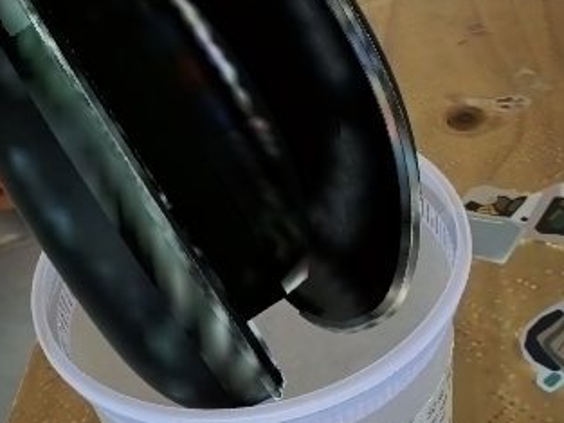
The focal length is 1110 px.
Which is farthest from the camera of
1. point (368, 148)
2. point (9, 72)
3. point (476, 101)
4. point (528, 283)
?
point (476, 101)

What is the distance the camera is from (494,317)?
45.0cm

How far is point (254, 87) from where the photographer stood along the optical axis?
32.1cm

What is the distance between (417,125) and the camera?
0.557 m

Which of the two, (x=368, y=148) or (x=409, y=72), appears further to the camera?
(x=409, y=72)

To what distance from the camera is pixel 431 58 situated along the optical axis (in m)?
0.600

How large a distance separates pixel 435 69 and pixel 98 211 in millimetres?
377

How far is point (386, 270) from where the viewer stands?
12.15 inches

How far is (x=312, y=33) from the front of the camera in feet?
1.018

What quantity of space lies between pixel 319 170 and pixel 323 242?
0.83 inches

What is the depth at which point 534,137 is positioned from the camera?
0.534 meters

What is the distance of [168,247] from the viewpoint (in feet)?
0.808

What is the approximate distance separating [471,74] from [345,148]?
28.2 centimetres

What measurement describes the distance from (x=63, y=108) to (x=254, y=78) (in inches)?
3.81

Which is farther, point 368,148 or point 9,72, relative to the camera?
point 368,148

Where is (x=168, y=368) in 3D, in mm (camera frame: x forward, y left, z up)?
(261, 26, -37)

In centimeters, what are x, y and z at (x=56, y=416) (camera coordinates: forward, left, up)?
(44.7, 9.0, -8.2)
